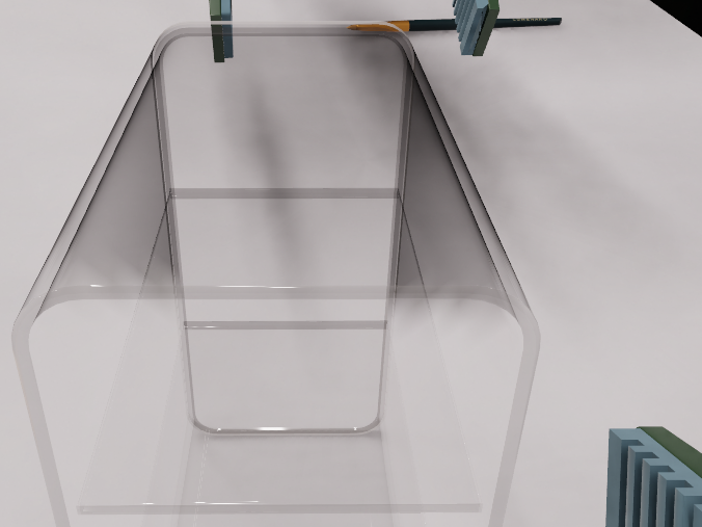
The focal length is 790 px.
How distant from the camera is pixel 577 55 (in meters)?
0.504

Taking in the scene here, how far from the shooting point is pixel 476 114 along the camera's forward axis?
42.8 centimetres

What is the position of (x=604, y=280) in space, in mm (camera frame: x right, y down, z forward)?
(96, 6, 311)

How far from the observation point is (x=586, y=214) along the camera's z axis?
34.9 cm

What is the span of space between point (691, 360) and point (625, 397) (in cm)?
3.3

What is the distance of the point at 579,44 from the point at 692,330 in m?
0.286

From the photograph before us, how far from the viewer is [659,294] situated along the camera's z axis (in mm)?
305

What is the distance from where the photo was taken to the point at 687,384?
267 mm

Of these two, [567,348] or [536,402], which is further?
[567,348]

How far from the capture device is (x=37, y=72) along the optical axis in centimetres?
45.7

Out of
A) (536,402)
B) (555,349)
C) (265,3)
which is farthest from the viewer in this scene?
(265,3)

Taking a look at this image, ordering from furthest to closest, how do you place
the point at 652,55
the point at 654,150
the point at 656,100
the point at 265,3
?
the point at 265,3
the point at 652,55
the point at 656,100
the point at 654,150

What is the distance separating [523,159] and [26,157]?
241 millimetres

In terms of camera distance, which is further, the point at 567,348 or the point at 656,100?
the point at 656,100

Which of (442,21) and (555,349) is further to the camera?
(442,21)

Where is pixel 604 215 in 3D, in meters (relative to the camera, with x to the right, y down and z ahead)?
(0.109, -0.021, 0.349)

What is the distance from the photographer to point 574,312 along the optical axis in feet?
0.965

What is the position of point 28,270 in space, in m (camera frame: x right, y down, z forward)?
(-0.125, 0.003, 0.300)

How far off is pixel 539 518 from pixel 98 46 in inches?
15.89

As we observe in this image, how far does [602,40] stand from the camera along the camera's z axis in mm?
528

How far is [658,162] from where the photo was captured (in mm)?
390

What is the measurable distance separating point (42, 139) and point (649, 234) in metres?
0.288
